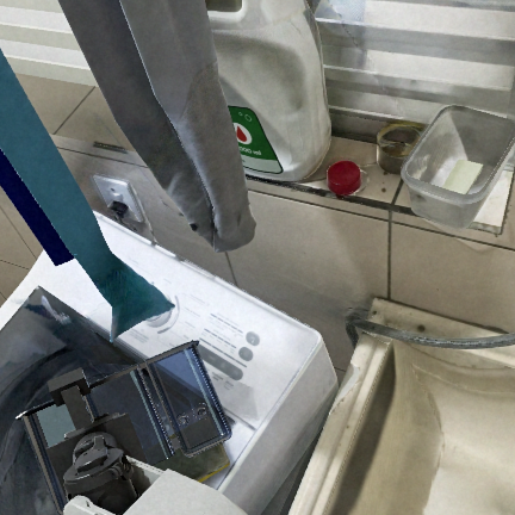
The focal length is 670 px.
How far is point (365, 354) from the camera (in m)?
1.11
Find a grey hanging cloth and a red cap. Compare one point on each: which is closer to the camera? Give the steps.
Grey hanging cloth: pixel (198, 154), depth ≈ 76.2 cm
Red cap: pixel (342, 172), depth ≈ 97.7 cm
Compare the depths: 76.2 < 97.7
Closer to the camera: grey hanging cloth
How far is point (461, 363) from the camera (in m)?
1.10
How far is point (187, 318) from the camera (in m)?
1.09
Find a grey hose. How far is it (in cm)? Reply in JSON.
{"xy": [507, 342], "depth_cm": 95.2}
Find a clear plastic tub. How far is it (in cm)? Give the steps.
Location: (444, 206)
Edges: (422, 217), (486, 113)
Apparent size = √((486 − 422)² + (217 − 113)²) = 122 px
Physical size ≈ 16.4 cm
Depth = focal length × physical size / apparent size = 670 × 16.4 / 122 = 90.1 cm
